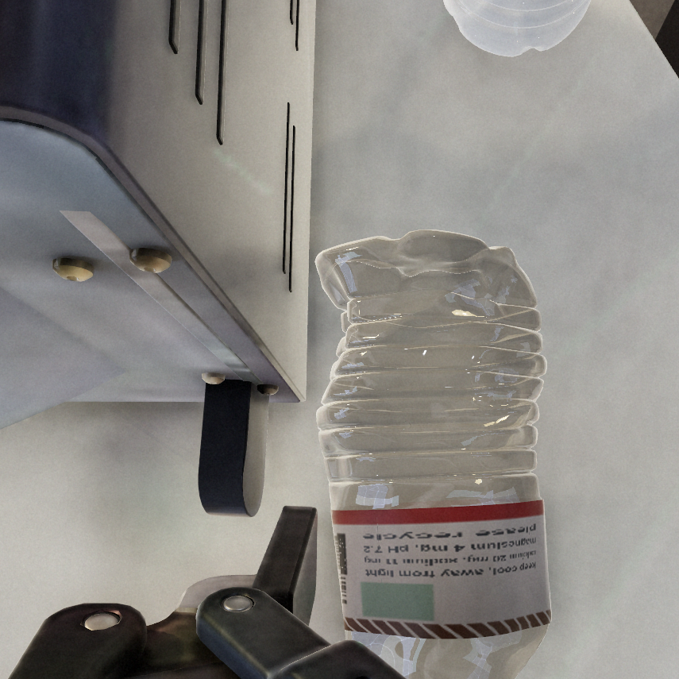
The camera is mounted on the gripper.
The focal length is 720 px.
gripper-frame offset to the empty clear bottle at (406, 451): left 22 millimetres / up 1 millimetre / forward 59 millimetres
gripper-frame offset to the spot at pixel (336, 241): left 50 millimetres / up 59 millimetres / forward 149 millimetres
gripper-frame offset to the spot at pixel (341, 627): left 47 millimetres / down 78 millimetres / forward 84 millimetres
